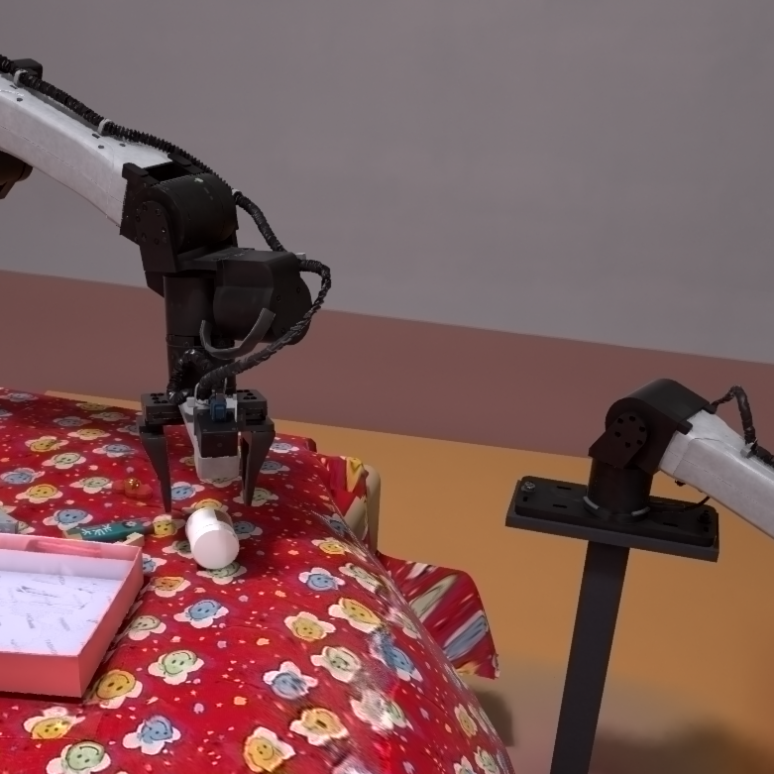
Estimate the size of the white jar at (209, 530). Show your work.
True span ≈ 5.8 cm
Edges: (202, 508), (222, 567)
Apparent span = √((222 - 202)² + (567 - 508)²) = 62 px
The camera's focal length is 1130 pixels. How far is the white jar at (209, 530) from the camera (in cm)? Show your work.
Distance from the camera = focal length · true span / apparent span = 1130 · 5.8 / 62 = 105.7 cm
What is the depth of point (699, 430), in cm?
102.9
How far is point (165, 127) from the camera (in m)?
2.55
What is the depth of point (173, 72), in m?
2.49
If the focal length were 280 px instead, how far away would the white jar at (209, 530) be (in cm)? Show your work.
Distance from the camera = focal length · true span / apparent span = 280 · 5.8 / 62 = 26.2 cm
